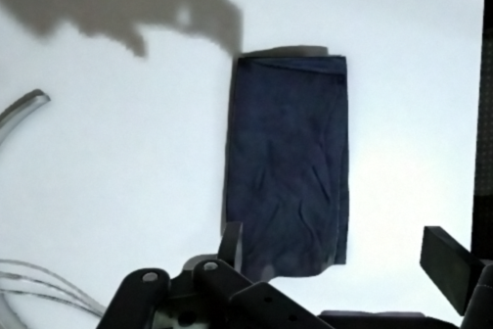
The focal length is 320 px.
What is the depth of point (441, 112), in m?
0.38
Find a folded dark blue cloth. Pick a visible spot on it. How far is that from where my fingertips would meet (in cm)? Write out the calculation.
Where the fingertips would meet: at (327, 231), depth ≈ 16.8 cm
Folded dark blue cloth: at (293, 212), depth ≈ 36.0 cm
Forward = object depth - fingertip depth = 36.0 - 16.8 = 19.2 cm
Right of the fingertips ≈ -0.6 cm
Down from the fingertips ≈ 2.5 cm
Distance = √(forward² + right² + down²) = √(19.2² + (-0.6)² + 2.5²) = 19.4 cm
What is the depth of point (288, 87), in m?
0.34
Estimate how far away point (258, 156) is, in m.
0.36
